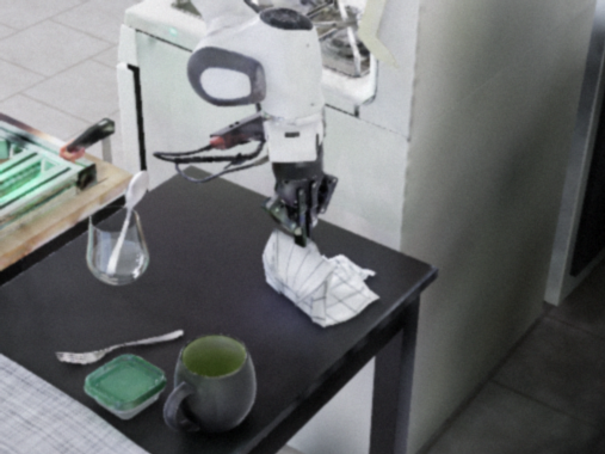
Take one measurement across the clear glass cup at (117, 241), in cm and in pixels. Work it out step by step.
Physical size ≈ 12.1 cm
Opposite edges: (117, 205), (117, 285)
Apparent size = 285 - 205 = 80 px
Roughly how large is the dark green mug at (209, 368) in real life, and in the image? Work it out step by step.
Physical size ≈ 13.0 cm
Opposite edges: (209, 333), (209, 432)
Apparent size = 432 - 333 = 99 px
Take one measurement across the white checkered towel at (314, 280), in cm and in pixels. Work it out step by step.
Physical size ≈ 17.5 cm
Opposite edges: (263, 254), (365, 307)
Apparent size = √((365 - 263)² + (307 - 254)²) = 115 px
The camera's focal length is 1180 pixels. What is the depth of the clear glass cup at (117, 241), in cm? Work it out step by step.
Distance = focal length × physical size / apparent size = 1180 × 12.1 / 80 = 178.5 cm
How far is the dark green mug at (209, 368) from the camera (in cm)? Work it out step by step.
Distance = focal length × physical size / apparent size = 1180 × 13.0 / 99 = 154.9 cm
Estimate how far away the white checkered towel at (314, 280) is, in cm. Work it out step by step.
Distance = focal length × physical size / apparent size = 1180 × 17.5 / 115 = 179.6 cm
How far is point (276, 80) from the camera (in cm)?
157.2
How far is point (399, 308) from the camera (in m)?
1.84
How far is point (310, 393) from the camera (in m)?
1.72
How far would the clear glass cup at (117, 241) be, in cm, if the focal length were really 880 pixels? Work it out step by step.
Distance = focal length × physical size / apparent size = 880 × 12.1 / 80 = 133.1 cm
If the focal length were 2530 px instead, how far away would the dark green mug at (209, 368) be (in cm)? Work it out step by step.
Distance = focal length × physical size / apparent size = 2530 × 13.0 / 99 = 332.2 cm
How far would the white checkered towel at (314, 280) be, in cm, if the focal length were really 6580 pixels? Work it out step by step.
Distance = focal length × physical size / apparent size = 6580 × 17.5 / 115 = 1001.3 cm
